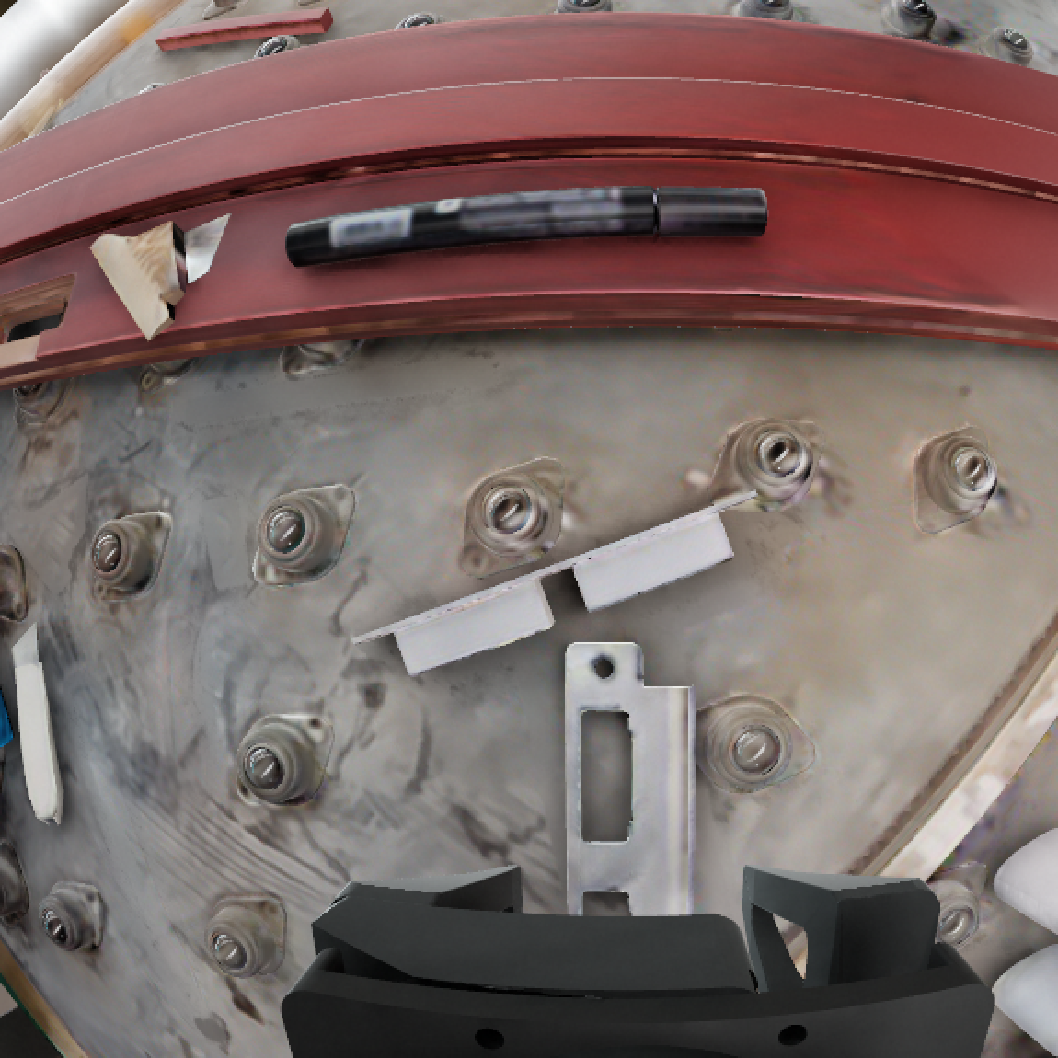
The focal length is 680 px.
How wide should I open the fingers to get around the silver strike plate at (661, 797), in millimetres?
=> I'd put it at 39 millimetres.
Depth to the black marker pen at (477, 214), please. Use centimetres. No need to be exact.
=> About 17 centimetres.
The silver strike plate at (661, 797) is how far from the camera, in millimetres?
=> It's roughly 197 millimetres from the lens.
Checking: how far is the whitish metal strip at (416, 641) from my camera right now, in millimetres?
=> The depth is 193 millimetres.
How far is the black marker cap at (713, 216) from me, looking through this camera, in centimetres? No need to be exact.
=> I'd estimate 18 centimetres.
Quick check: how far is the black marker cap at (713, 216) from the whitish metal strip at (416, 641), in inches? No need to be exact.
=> 6 inches
